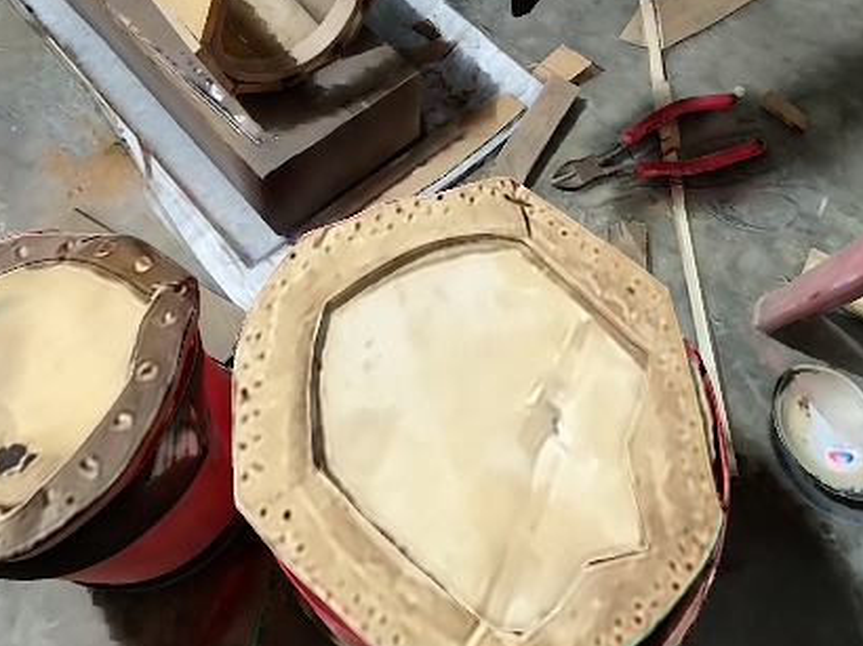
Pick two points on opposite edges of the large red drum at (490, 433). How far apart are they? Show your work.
True size: about 22.8 cm
Edges: (231, 440), (721, 427)
Size in pixels = sqrt((721 - 231)^2 + (440 - 427)^2) = 490 px
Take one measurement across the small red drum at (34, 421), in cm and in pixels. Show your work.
True size: about 19.7 cm
Edges: (25, 580), (46, 229)
Size in pixels = sqrt((46 - 25)^2 + (580 - 229)^2) = 352 px
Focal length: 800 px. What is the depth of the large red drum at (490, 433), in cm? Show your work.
Depth = focal length * true size / size in pixels = 800 * 22.8 / 490 = 37.2 cm
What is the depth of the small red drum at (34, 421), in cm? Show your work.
Depth = focal length * true size / size in pixels = 800 * 19.7 / 352 = 44.8 cm
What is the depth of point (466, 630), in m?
0.326
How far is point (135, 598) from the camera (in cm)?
60.5
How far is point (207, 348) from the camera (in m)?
0.686
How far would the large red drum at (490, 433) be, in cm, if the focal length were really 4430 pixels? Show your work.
Depth = focal length * true size / size in pixels = 4430 * 22.8 / 490 = 206.1 cm
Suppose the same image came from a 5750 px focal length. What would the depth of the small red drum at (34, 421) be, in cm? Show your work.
Depth = focal length * true size / size in pixels = 5750 * 19.7 / 352 = 321.8 cm
